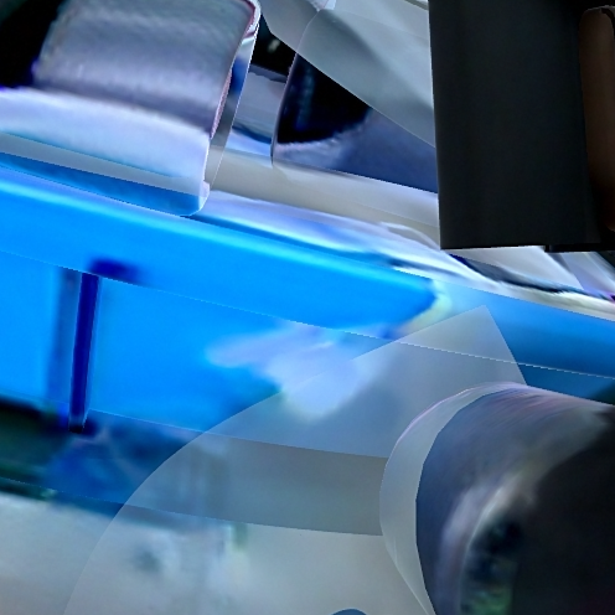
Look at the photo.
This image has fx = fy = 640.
What's the camera's distance to the handheld appliance near x=568, y=539? Answer in m.
Answer:
0.089 metres
Pixel x=372, y=329 and pixel x=47, y=9: which one is nearer to the camera?
Answer:
Pixel x=47, y=9
Which one is more distant from the lens: pixel x=575, y=314 or pixel x=599, y=437?
Answer:
Pixel x=575, y=314
Give the depth of pixel x=21, y=202 relative to the camera. Answer in m.
Answer:
0.123 metres
